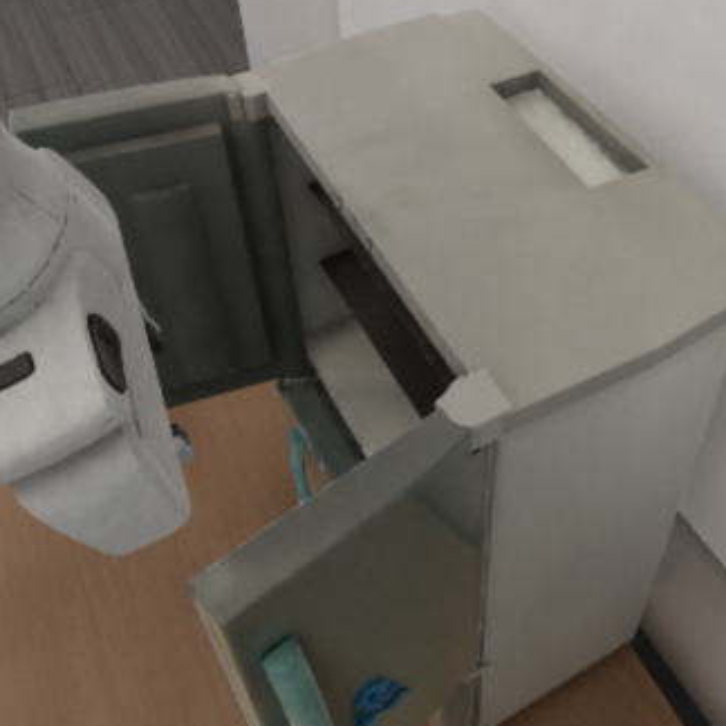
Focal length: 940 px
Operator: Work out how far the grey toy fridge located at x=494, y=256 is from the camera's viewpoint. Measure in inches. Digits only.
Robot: 23.8
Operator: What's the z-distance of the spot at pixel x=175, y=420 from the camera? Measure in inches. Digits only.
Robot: 49.2
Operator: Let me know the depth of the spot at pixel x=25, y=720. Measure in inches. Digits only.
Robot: 40.8
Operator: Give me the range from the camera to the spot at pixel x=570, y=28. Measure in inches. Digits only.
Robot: 28.7
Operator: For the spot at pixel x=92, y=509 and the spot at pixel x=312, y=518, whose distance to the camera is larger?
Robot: spot at pixel x=312, y=518
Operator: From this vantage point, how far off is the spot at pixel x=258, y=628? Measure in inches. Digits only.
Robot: 19.5
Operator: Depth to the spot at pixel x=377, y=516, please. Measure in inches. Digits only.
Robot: 19.8
